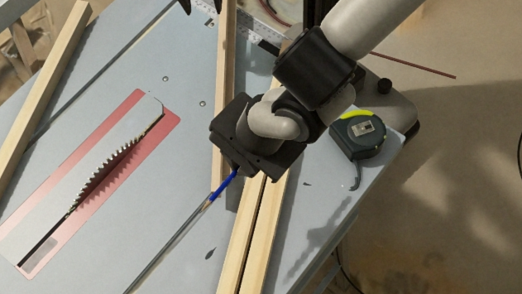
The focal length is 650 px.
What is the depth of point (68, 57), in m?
1.122
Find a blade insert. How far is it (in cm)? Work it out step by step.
Location: (91, 152)
Edges: (8, 260), (162, 103)
Size in pixels = √((162 - 8)² + (260 - 103)²) = 220 px
True size ≈ 33.4 cm
Distance = focal length · true size / size in pixels = 650 · 33.4 / 220 = 98.7 cm
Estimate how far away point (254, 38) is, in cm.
111.4
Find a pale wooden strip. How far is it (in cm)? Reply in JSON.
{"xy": [231, 8], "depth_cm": 111.4}
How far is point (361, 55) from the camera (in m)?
0.603
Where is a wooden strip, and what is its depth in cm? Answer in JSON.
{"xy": [246, 293], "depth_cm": 87.0}
